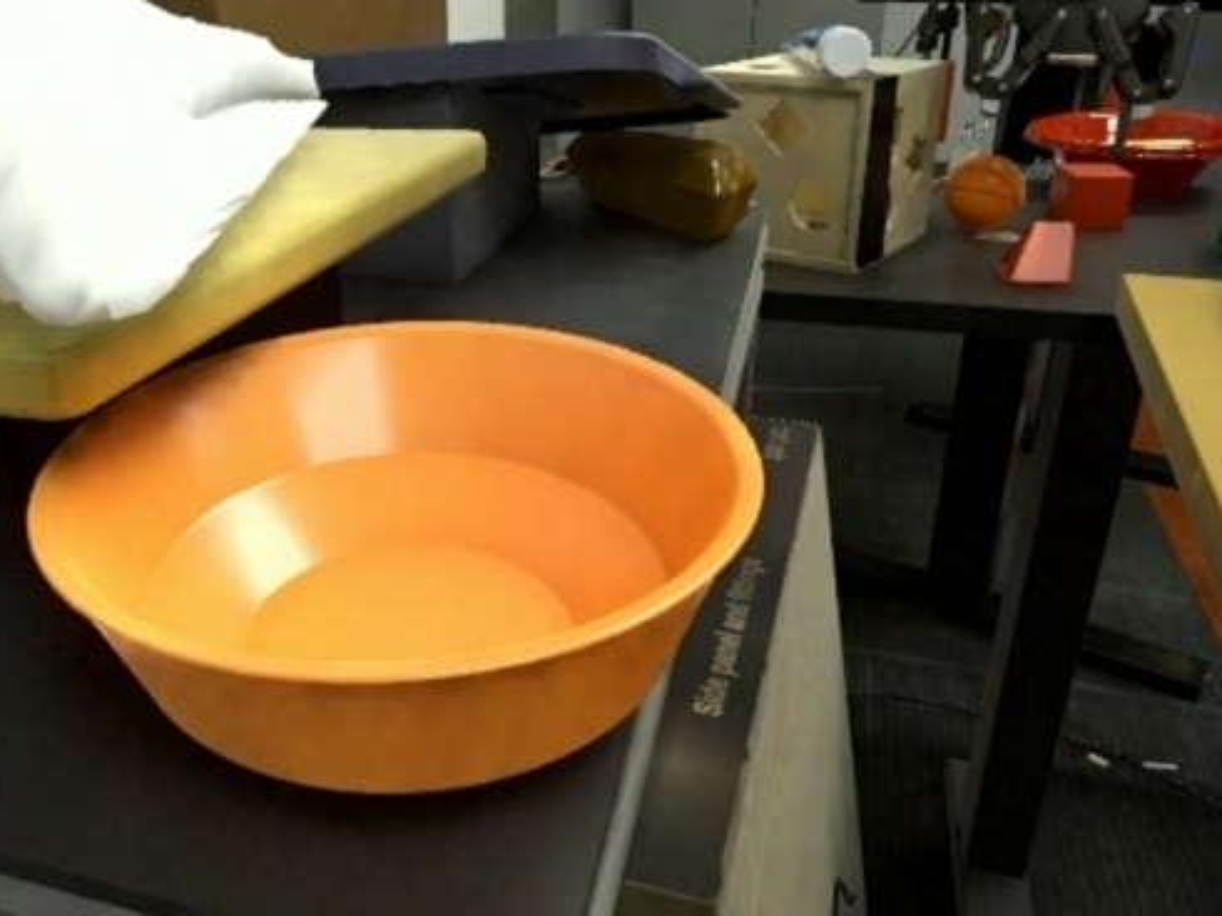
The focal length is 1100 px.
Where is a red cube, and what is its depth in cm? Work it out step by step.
Location: (1103, 207)
Edges: (1090, 164), (1090, 231)
Size in the image = 231 - 164 = 67 px
Actual size ≈ 5.5 cm
Depth = focal length * actual size / size in the image = 1100 * 5.5 / 67 = 90.3 cm
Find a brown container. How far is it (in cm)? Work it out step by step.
Location: (705, 200)
Edges: (642, 218), (672, 137)
Size in the image = sqrt((672 - 642)^2 + (218 - 137)^2) = 86 px
Actual size ≈ 5.1 cm
Depth = focal length * actual size / size in the image = 1100 * 5.1 / 86 = 65.2 cm
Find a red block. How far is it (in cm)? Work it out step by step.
Location: (1031, 260)
Edges: (1036, 222), (1036, 286)
Size in the image = 286 - 222 = 64 px
Actual size ≈ 4.7 cm
Depth = focal length * actual size / size in the image = 1100 * 4.7 / 64 = 80.8 cm
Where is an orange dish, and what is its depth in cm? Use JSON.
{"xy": [451, 623], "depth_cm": 28.1}
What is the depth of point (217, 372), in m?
0.330
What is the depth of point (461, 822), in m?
0.226
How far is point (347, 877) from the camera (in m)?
0.214
